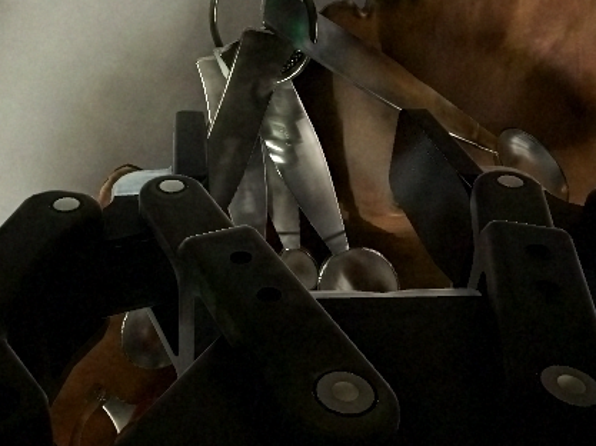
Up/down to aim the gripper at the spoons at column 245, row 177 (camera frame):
Down
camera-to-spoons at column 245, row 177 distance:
20.5 centimetres
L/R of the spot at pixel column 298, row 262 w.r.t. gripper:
Right
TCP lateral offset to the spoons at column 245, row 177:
1.0 centimetres to the left
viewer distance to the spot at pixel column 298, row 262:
24.9 centimetres
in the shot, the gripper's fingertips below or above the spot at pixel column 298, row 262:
Above
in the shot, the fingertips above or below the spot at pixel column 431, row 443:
Above
